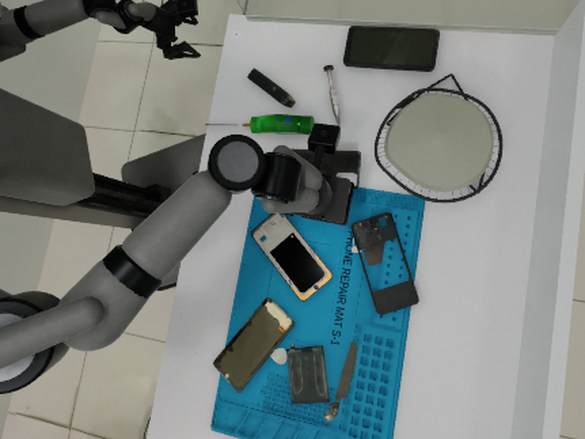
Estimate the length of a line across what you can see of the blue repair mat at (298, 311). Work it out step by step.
True size ≈ 30.1 cm
Endpoints: (233, 303), (408, 327)
Apparent size = √((408 − 233)² + (327 − 303)²) = 177 px
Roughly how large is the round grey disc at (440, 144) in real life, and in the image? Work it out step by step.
True size ≈ 19.9 cm
Endpoints: (399, 102), (484, 188)
Apparent size = √((484 − 399)² + (188 − 102)²) = 121 px
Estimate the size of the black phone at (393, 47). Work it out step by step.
True size ≈ 16.0 cm
Endpoints: (346, 45), (436, 50)
Apparent size = √((436 − 346)² + (50 − 45)²) = 90 px
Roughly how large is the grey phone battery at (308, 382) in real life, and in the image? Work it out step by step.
True size ≈ 8.9 cm
Endpoints: (305, 346), (310, 403)
Apparent size = √((310 − 305)² + (403 − 346)²) = 57 px
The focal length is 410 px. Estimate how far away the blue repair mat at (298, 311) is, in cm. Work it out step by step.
Distance from the camera = focal length × true size ÷ apparent size = 410 × 30.1 ÷ 177 = 69.7 cm
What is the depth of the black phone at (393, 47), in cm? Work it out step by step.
Distance from the camera = focal length × true size ÷ apparent size = 410 × 16.0 ÷ 90 = 72.9 cm
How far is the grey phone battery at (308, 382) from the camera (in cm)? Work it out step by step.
Distance from the camera = focal length × true size ÷ apparent size = 410 × 8.9 ÷ 57 = 64.0 cm
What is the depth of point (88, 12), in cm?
82.6
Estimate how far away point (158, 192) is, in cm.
131.9
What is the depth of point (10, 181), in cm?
66.9
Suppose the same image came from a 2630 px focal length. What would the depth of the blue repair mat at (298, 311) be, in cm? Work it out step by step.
Distance from the camera = focal length × true size ÷ apparent size = 2630 × 30.1 ÷ 177 = 447.2 cm
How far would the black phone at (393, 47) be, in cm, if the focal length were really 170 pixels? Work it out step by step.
Distance from the camera = focal length × true size ÷ apparent size = 170 × 16.0 ÷ 90 = 30.2 cm
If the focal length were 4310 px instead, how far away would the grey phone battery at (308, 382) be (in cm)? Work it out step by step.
Distance from the camera = focal length × true size ÷ apparent size = 4310 × 8.9 ÷ 57 = 673.0 cm
